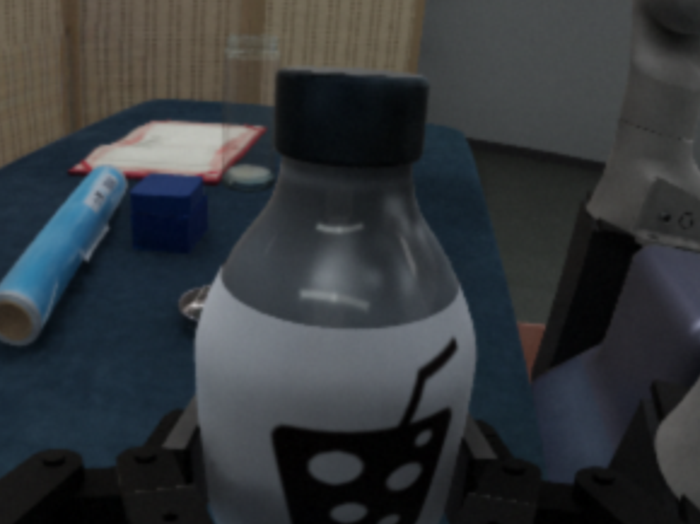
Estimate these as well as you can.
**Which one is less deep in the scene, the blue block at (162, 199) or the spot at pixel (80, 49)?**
the blue block at (162, 199)

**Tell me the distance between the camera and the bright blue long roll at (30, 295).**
35.1cm

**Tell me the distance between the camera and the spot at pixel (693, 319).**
45.3cm

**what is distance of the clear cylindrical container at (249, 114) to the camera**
63.4cm

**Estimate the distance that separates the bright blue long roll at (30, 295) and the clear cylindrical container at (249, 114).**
36.1cm

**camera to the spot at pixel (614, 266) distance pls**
70.7cm

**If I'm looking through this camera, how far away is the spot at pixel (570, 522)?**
9.8cm

